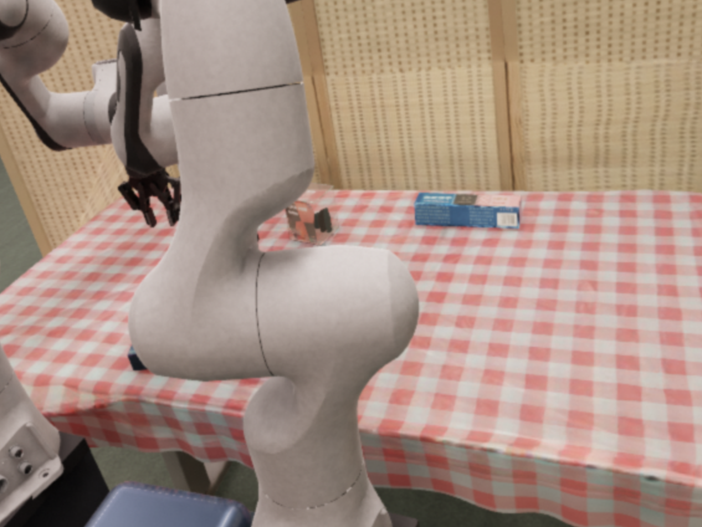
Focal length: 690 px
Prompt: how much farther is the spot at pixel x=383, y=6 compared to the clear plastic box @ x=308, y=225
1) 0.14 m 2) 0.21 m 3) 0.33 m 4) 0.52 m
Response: 2) 0.21 m

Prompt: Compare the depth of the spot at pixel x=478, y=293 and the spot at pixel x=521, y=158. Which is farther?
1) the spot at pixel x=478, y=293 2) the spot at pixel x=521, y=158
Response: 2) the spot at pixel x=521, y=158

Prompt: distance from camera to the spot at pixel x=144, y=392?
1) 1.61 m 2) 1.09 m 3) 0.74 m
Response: 2) 1.09 m

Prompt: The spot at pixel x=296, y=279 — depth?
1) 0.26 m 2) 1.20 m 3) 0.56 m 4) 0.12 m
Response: 3) 0.56 m

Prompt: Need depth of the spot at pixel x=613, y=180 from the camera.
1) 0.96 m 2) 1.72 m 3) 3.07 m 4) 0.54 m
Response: 2) 1.72 m

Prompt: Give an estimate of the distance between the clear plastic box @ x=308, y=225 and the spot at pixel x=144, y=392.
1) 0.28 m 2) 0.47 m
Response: 2) 0.47 m

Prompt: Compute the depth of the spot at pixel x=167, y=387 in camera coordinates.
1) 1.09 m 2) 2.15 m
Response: 1) 1.09 m

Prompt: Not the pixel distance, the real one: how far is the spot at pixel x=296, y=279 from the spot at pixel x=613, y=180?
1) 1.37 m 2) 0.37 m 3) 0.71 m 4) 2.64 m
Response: 1) 1.37 m

